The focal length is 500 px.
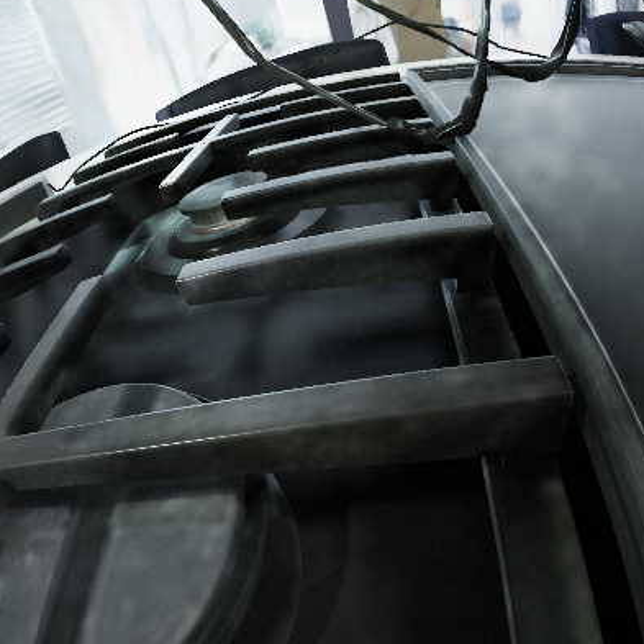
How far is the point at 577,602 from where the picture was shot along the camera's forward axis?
0.202ft

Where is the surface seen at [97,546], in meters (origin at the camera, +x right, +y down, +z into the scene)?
(-0.055, 0.051, 0.103)

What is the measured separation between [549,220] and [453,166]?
0.151 ft

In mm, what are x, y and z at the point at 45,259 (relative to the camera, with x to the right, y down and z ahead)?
(-118, -32, 195)

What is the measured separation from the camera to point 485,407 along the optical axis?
2.90 inches

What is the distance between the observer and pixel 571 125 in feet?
0.682

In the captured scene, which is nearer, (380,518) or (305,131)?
(380,518)

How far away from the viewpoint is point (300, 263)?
0.424ft

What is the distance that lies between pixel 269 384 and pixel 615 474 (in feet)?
0.456

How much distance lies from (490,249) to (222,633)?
11.1 centimetres

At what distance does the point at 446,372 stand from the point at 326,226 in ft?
0.705

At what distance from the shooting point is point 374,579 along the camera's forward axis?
115 mm

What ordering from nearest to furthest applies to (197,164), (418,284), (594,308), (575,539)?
(575,539), (594,308), (418,284), (197,164)

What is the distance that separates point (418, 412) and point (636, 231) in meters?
0.096

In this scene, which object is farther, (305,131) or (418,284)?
(305,131)

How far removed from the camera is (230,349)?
0.212 meters

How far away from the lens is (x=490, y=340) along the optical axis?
0.380 ft

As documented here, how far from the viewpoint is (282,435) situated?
7.9 centimetres

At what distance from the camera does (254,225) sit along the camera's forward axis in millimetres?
284

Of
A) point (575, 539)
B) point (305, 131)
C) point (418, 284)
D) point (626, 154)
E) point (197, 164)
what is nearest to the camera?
point (575, 539)

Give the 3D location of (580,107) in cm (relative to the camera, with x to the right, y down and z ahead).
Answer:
(13.6, -12.4, 23.5)
